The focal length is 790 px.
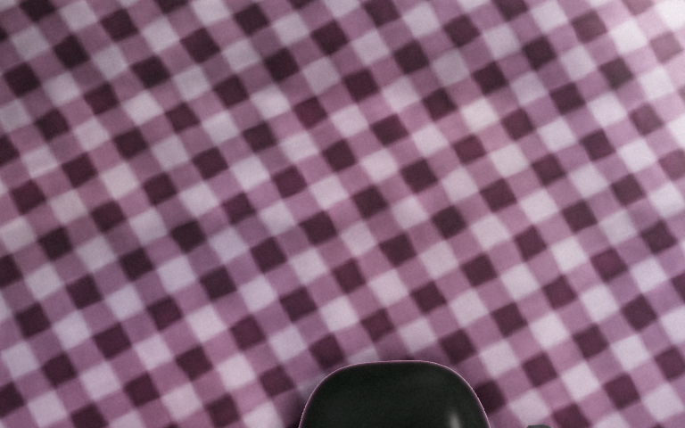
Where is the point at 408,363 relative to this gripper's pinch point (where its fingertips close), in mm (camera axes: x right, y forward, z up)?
(7, 1, 16)

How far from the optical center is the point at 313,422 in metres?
0.109

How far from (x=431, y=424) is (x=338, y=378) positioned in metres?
0.014

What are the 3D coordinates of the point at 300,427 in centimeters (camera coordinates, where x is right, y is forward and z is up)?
(-0.6, 11.0, -3.0)

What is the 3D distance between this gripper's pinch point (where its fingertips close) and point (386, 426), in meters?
0.010

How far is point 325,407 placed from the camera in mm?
108

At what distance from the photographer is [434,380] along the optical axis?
0.108 metres

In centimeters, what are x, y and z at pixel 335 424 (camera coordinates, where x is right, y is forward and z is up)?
(-0.1, 10.7, -2.9)

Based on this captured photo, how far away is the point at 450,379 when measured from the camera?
109 millimetres

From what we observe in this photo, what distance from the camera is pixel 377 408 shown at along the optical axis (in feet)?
0.350

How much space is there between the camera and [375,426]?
0.348 feet

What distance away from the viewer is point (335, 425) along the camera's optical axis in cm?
10.7

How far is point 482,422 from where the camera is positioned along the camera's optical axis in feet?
0.354

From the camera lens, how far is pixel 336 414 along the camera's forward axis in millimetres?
107

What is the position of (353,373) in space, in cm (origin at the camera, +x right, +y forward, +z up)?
(0.2, 11.0, -2.2)
